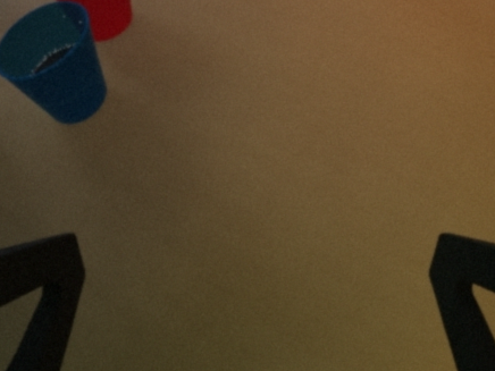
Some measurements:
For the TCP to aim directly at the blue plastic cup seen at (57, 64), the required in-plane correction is 12.5 cm to the left and 4.9 cm up.
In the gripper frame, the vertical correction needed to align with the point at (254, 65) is 3.3 cm up.
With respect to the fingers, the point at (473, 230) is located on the right.
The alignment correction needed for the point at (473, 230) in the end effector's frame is 18.2 cm to the right and 7.5 cm down.
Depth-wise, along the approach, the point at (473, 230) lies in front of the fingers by 14.6 cm.
